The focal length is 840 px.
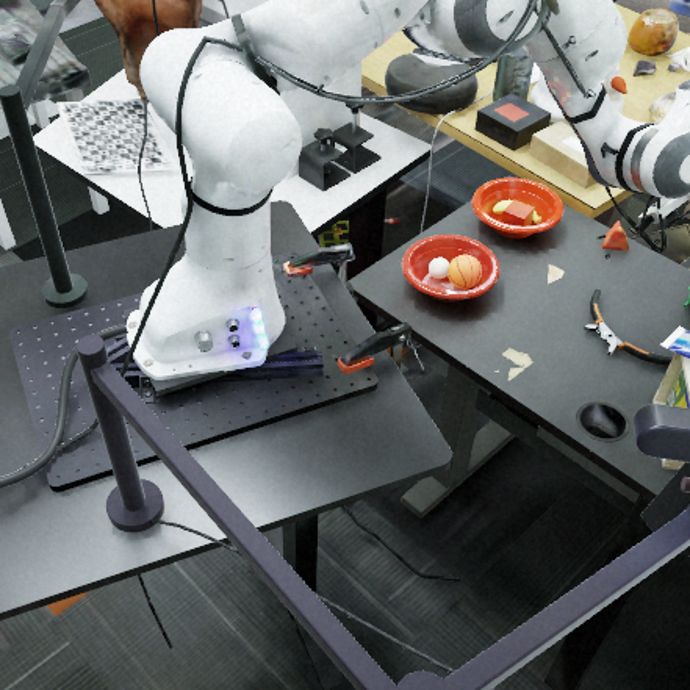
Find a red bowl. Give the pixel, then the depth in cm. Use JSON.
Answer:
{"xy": [520, 190], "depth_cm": 175.1}

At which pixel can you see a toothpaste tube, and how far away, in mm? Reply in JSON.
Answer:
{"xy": [679, 340], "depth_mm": 1298}

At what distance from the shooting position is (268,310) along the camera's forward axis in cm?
112.9

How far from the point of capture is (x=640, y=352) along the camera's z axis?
146.6 cm

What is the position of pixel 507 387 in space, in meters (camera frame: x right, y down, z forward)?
(0.271, 0.072, 1.423)

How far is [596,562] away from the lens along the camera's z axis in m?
2.033

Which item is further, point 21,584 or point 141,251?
point 141,251

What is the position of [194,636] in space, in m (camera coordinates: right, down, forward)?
(-0.341, 0.662, 1.863)

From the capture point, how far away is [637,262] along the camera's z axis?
165.8 centimetres

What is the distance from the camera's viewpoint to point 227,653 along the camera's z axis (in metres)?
1.838

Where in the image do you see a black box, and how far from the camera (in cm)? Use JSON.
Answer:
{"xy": [509, 111], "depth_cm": 188.4}

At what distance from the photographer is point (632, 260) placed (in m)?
1.661

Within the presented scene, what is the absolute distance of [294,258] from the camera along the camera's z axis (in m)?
1.335

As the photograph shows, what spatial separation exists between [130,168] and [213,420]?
106.4cm

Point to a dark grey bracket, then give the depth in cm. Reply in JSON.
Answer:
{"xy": [319, 174], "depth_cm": 191.5}

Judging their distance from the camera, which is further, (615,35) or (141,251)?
(141,251)

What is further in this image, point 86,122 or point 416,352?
point 416,352

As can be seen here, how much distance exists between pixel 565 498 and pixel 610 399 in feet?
2.678

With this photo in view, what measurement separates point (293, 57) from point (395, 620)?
136.5 centimetres

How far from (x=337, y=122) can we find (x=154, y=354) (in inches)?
41.90

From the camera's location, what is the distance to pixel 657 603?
1.964 m
